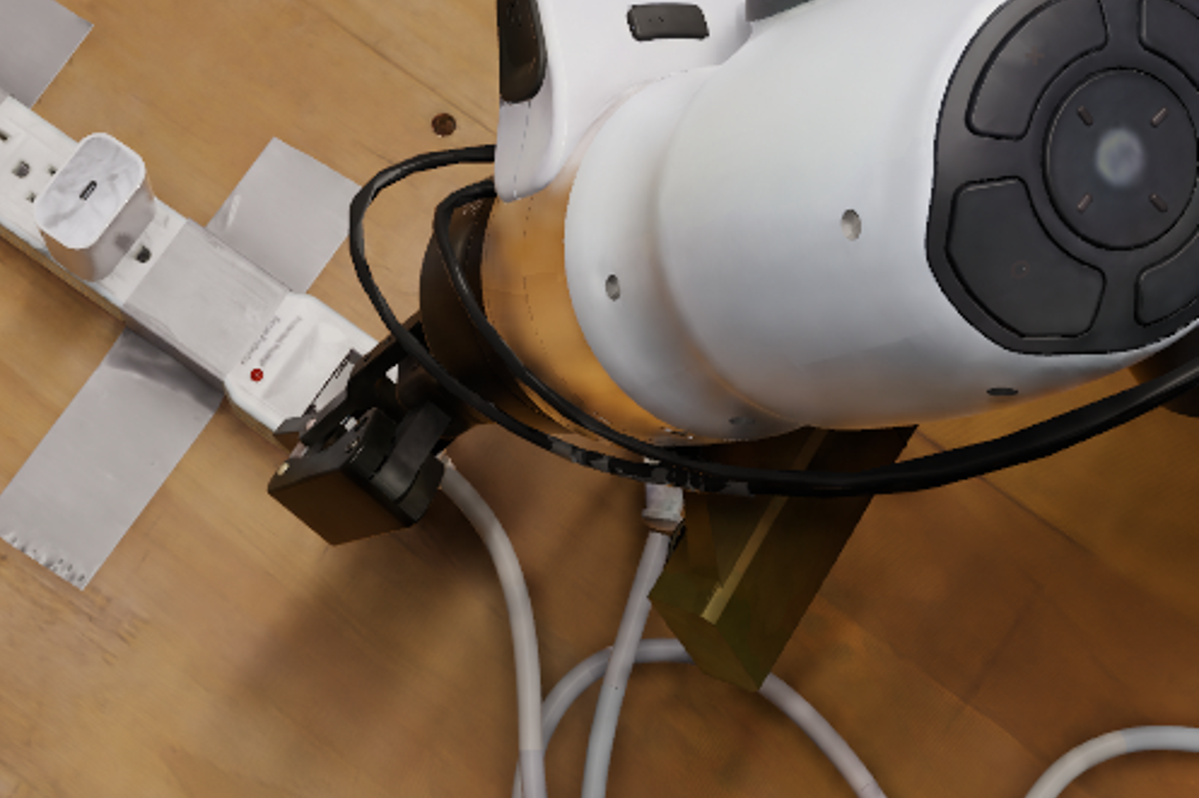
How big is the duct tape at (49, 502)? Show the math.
True size ≈ 18.8 cm
Edges: (24, 552), (316, 161)
Apparent size = √((316 - 24)² + (552 - 161)²) = 488 px
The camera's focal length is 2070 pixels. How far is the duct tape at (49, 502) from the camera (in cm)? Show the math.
Depth = focal length · true size / apparent size = 2070 · 18.8 / 488 = 79.7 cm
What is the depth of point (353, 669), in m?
0.767
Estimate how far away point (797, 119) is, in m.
0.387
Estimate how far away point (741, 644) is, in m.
0.535
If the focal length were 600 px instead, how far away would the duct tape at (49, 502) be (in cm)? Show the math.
Depth = focal length · true size / apparent size = 600 · 18.8 / 488 = 23.1 cm
